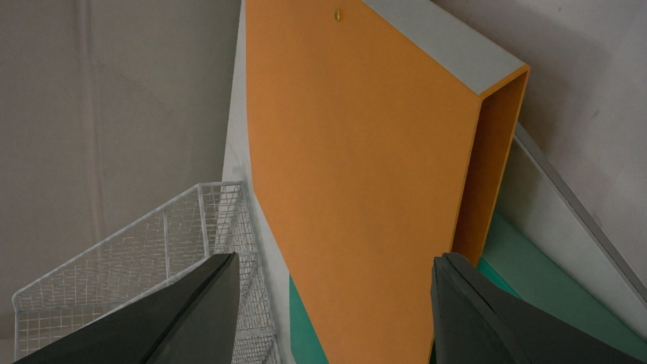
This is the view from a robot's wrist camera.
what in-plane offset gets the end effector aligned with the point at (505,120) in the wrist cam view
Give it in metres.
Right by 0.054 m, up by 0.044 m.
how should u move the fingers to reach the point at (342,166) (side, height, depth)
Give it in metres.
Right by 0.007 m, up by 0.017 m, forward by 0.159 m.
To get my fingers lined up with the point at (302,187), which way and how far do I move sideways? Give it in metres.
Left by 0.016 m.
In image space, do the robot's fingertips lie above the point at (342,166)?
No.
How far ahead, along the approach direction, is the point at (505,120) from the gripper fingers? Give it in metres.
0.051 m.
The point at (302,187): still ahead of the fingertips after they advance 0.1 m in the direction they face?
Yes.
